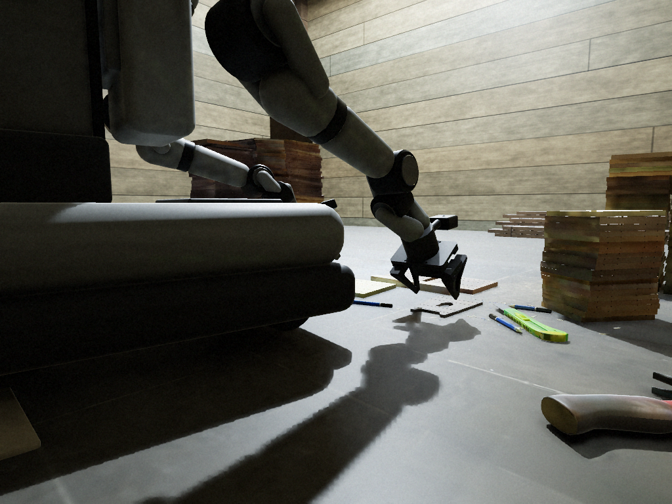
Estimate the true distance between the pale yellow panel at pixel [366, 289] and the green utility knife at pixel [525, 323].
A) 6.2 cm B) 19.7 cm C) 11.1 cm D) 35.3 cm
D)
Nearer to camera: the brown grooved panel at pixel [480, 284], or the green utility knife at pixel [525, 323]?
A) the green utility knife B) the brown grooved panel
A)
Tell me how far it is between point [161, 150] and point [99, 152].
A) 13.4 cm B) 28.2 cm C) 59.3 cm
B)
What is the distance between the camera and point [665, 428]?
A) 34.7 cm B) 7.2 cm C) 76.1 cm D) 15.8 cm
A)
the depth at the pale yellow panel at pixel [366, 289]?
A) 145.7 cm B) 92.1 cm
B)
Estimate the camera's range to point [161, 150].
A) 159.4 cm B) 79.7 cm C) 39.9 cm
B)
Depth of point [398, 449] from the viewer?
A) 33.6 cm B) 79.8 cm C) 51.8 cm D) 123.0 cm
A)
